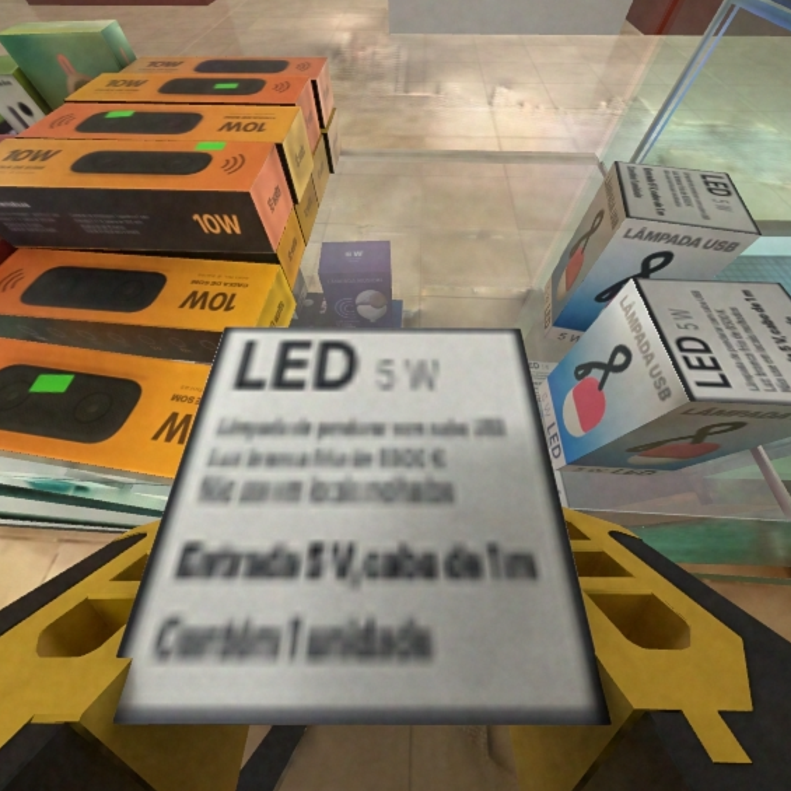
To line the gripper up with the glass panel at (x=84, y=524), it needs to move 0.263 metres to the left.
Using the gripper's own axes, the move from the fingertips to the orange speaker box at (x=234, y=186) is 0.097 metres to the left, 0.101 metres up and 0.152 metres forward.
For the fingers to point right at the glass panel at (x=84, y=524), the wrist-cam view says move down.
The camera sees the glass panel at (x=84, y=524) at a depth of 0.254 metres.
